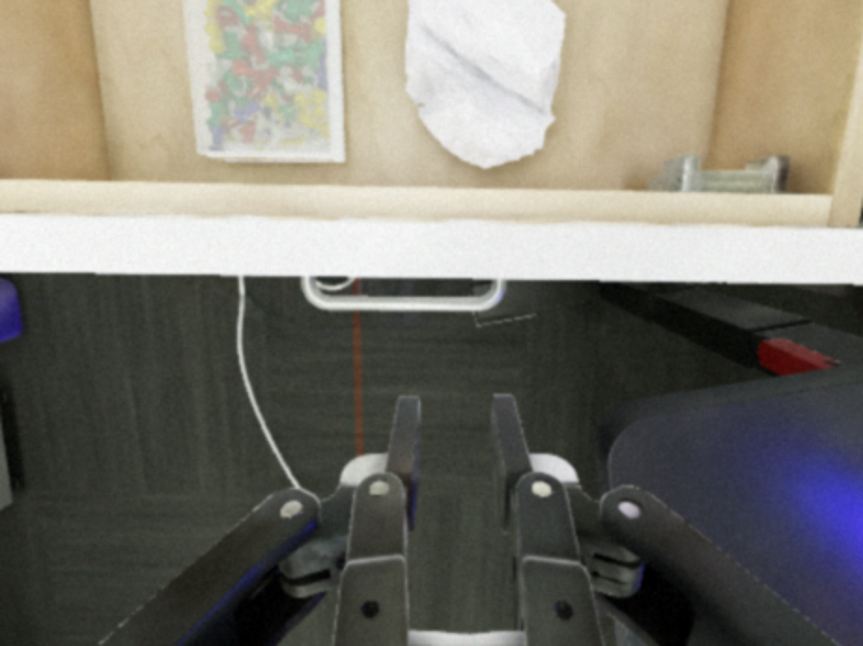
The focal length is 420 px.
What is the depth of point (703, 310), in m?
0.546
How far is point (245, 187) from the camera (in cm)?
15.7
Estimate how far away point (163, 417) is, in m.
1.021
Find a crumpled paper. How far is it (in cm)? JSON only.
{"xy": [510, 53], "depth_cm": 18.1}
